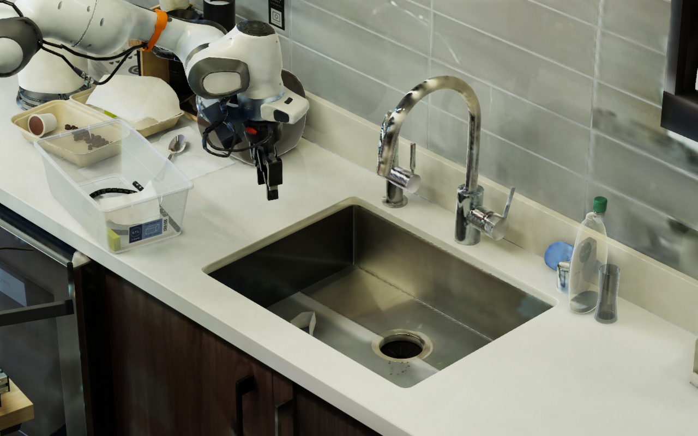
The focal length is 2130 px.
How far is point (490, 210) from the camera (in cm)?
407.1
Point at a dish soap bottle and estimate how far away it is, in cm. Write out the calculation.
Location: (580, 261)
Endpoints: (576, 312), (603, 196)
Size in the image = sqrt((603 - 576)**2 + (312 - 196)**2) = 119 px
True size ~ 22.6 cm
Distance = focal length * true size / size in the image = 2130 * 22.6 / 119 = 404.5 cm
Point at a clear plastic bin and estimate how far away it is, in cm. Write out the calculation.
Location: (79, 160)
Endpoints: (75, 219), (151, 143)
Size in the image = sqrt((151 - 75)**2 + (219 - 143)**2) = 107 px
True size ~ 21.5 cm
Distance = focal length * true size / size in the image = 2130 * 21.5 / 107 = 428.0 cm
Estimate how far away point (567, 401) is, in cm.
367.0
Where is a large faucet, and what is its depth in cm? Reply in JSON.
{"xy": [490, 220], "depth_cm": 404.5}
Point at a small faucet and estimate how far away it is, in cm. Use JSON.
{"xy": [403, 177], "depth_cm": 419.3}
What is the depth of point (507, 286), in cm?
404.2
